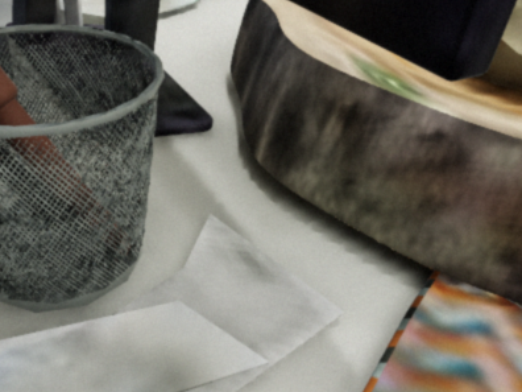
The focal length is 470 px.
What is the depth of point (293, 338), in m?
0.168
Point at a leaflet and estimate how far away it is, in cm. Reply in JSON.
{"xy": [219, 293], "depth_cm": 18.3}
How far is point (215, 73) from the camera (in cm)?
36.6
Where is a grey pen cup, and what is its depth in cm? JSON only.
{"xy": [1, 251], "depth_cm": 15.5}
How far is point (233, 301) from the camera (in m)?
0.180
